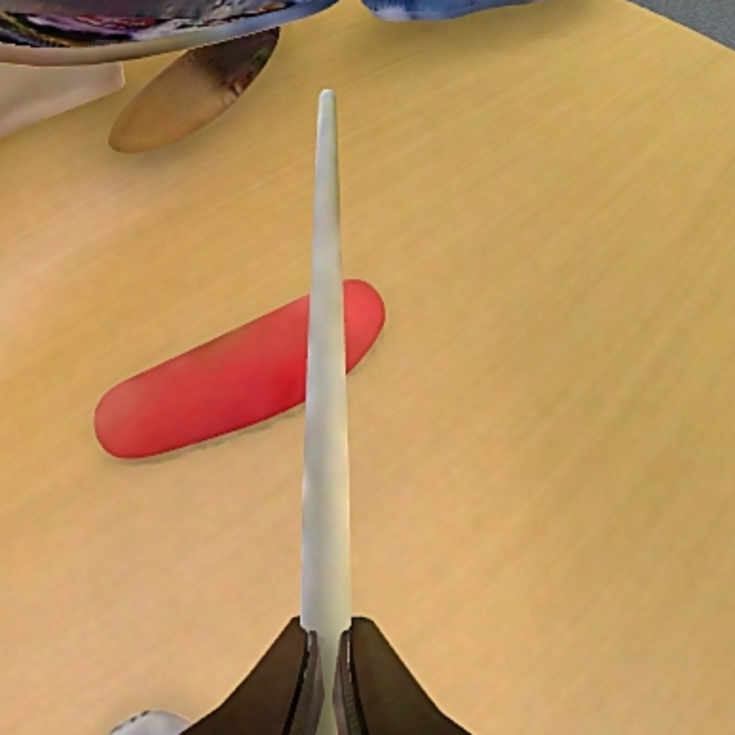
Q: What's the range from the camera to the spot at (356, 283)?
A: Roughly 21.7 cm from the viewpoint.
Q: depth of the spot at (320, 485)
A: The spot at (320, 485) sits about 9.3 cm away.
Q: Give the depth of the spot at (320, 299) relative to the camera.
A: I'd estimate 11.3 cm.
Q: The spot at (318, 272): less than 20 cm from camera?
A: Yes
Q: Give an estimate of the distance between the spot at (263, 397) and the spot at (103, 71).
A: Around 22.6 cm, point to point.
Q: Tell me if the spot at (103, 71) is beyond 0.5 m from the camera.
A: No
